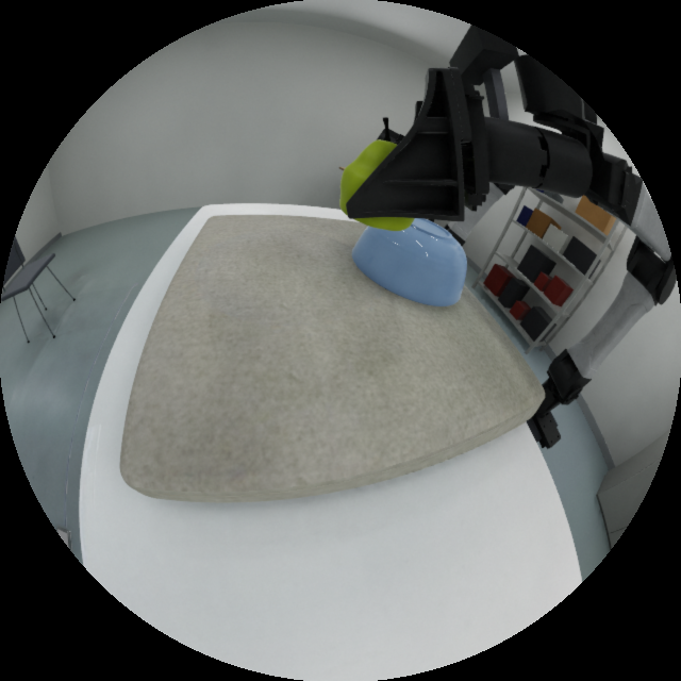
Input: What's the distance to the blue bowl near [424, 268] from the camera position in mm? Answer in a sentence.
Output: I'd estimate 283 millimeters.
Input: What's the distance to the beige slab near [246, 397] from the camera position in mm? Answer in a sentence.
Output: I'd estimate 166 millimeters.
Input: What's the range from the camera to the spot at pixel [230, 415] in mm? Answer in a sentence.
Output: The spot at pixel [230, 415] sits about 153 millimeters away.
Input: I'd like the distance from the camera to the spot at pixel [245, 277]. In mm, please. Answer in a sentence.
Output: It's about 267 millimeters away.
